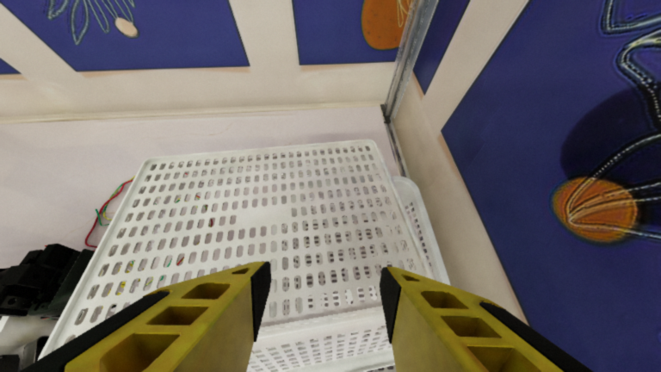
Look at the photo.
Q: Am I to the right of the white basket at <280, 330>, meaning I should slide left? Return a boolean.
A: true
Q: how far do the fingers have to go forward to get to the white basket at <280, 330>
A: 22 mm
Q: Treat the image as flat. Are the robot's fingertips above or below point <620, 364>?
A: above
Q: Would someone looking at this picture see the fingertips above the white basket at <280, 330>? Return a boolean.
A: true
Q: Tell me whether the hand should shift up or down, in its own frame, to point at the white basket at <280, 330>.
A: down
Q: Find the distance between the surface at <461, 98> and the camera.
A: 358 mm
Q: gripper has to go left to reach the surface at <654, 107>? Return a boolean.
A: false
